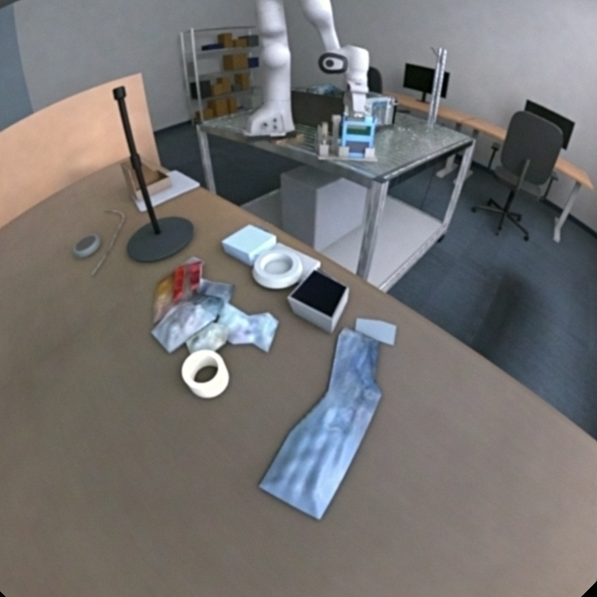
Operator: How far apart, point to point, are the stand at pixel 177,232 and the small open box at pixel 320,298? Answer in a sentence.
Robot: The distance from the stand at pixel 177,232 to the small open box at pixel 320,298 is 455 millimeters.
Operator: Which object, the stand at pixel 177,232 or the tape roll at pixel 192,368, has more distance to the camera? Answer in a sentence.
Robot: Of the pair the stand at pixel 177,232 and the tape roll at pixel 192,368, the one farther out is the stand.
Operator: Q: distance between the round white holder at pixel 288,269 and the crumpled bag at pixel 256,335? Answer in a sentence.
Robot: As the crow flies, the round white holder at pixel 288,269 to the crumpled bag at pixel 256,335 is 178 millimeters.
